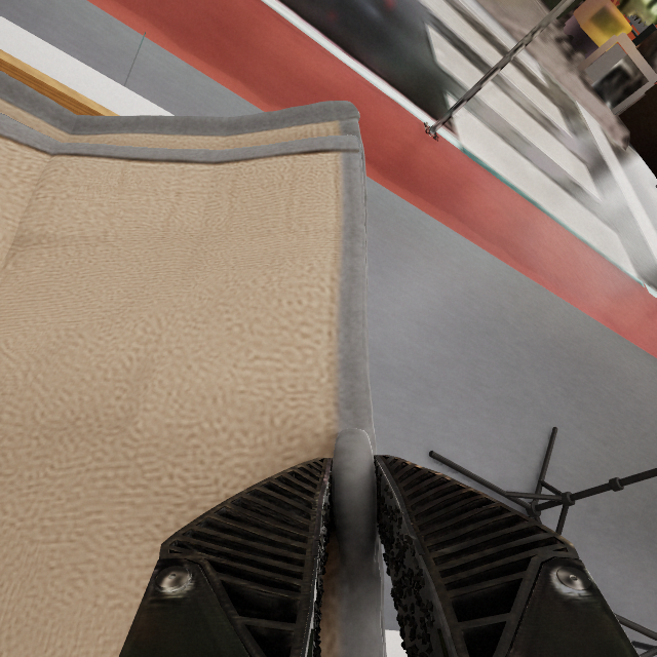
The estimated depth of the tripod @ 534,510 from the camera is 1815 millimetres.
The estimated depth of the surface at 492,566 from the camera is 89 millimetres.
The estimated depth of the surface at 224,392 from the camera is 182 millimetres.
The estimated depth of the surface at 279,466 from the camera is 152 millimetres.
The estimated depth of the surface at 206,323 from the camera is 207 millimetres.
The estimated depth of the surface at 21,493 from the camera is 167 millimetres.
